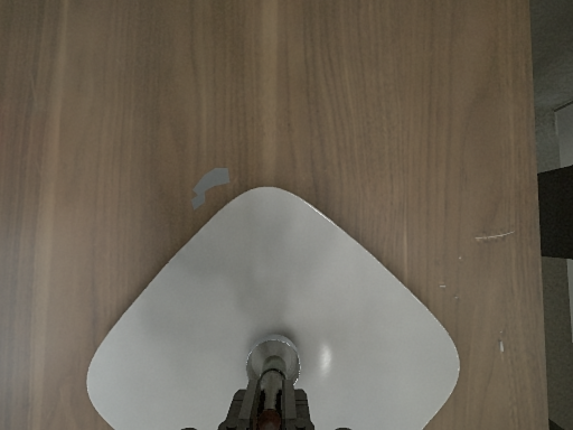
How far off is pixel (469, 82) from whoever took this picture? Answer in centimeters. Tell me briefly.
Pixel (469, 82) has a depth from the camera of 23.1 cm.

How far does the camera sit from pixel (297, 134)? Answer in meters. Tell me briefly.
The estimated depth of pixel (297, 134) from the camera is 0.227 m.

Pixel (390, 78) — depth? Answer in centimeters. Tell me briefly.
The range from the camera to pixel (390, 78) is 23.1 cm.

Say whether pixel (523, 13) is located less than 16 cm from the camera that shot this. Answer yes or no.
No.

